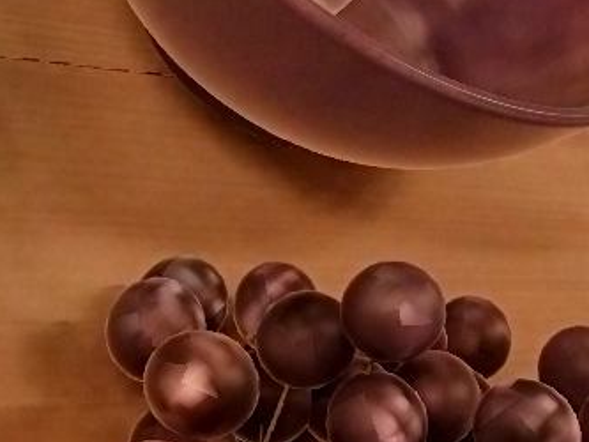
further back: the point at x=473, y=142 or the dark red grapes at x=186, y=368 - The point at x=473, y=142.
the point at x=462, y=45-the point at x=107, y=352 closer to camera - The point at x=107, y=352.
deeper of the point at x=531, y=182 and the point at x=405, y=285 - The point at x=531, y=182.
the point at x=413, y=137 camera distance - 0.26 m.
